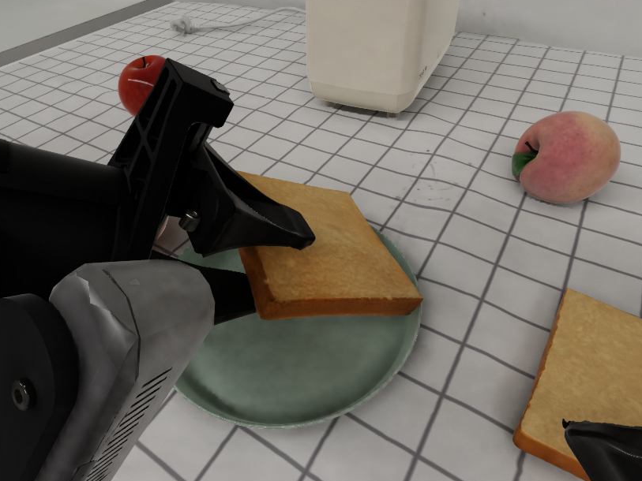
(1) How far is the pink peach at <561, 167> from where the picture was taken in centimeters? Tell me briefly.
Solution: Roughly 32.7 centimeters.
(2) Report the depth value at the white power cord at <182, 25>. Report lengths in centimeters. Tell me briefly.
Solution: Roughly 73.1 centimeters from the viewpoint.
(3) From where this photo was taken, how far away is the point at <98, 199> in centimeters? Tell me briefly.
Solution: Maybe 12.0 centimeters.
(4) What is the distance between the camera and the point at <227, 148> in centimeters? Tell me briefly.
Solution: 45.5 centimeters, roughly.
(5) Judge whether the point at <456, 470> lies more than 54 centimeters away from the camera.
Solution: nope
(6) Checking: how far is the point at <558, 24> from my camera right now in centimeters? Tell me briefly.
Solution: That's 62.4 centimeters.
(7) Please give distance of the pink peach at <561, 167> from the point at <558, 24>. Report lengths in centimeters. Tell me briefly.
Solution: Somewhere around 43.6 centimeters.
